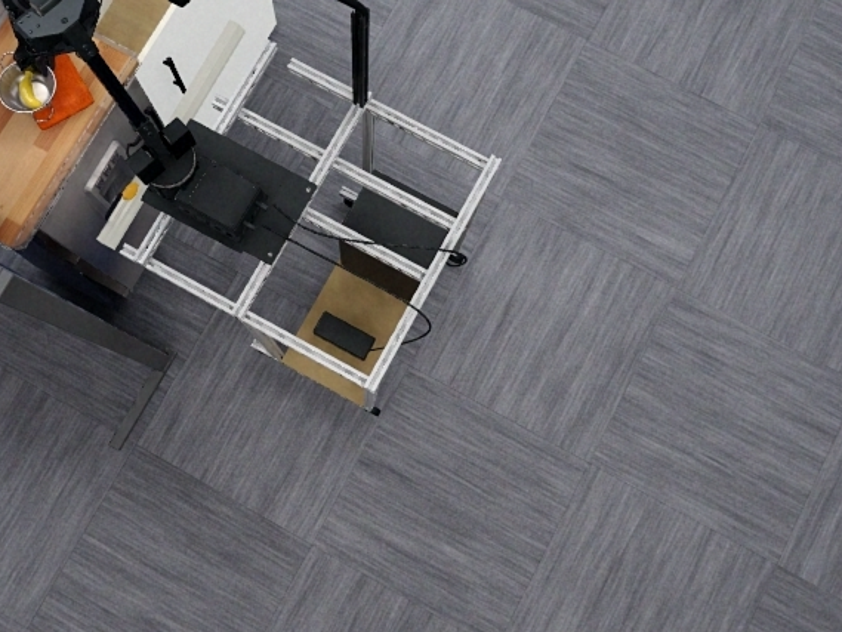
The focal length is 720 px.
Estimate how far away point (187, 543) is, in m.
1.742
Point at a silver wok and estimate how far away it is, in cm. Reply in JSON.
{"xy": [8, 92], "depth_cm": 122.7}
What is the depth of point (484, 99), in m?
1.897
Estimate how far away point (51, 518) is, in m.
1.753
